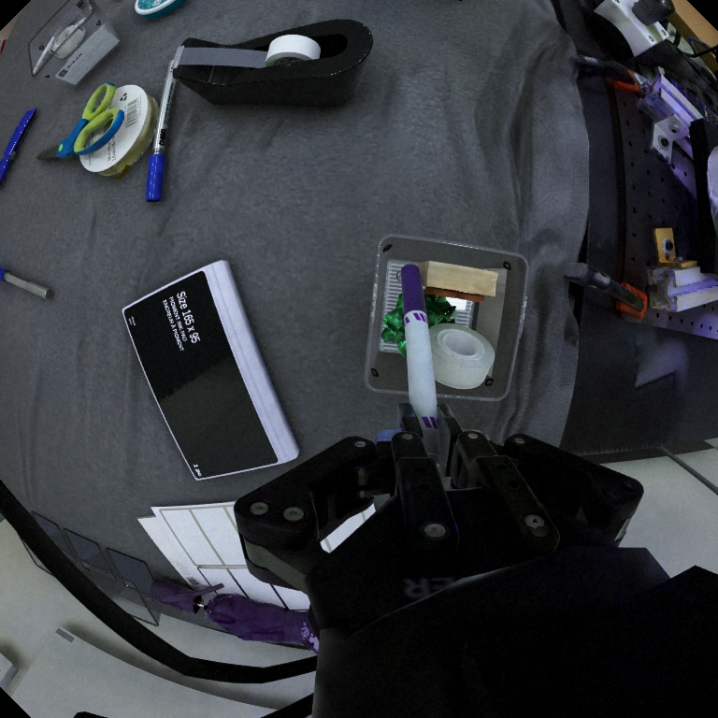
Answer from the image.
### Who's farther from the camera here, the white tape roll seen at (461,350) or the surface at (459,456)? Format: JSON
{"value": "white tape roll seen at (461,350)"}

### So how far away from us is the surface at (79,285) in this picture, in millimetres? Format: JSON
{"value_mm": 274}

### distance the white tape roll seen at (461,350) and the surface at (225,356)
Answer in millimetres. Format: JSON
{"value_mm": 195}

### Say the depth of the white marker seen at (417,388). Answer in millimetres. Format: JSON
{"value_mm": 165}

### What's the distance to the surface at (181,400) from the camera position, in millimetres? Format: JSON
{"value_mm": 284}

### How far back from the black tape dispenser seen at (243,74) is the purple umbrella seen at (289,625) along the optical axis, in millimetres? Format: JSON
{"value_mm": 165}

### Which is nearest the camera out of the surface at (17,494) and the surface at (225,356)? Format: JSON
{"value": "surface at (225,356)"}

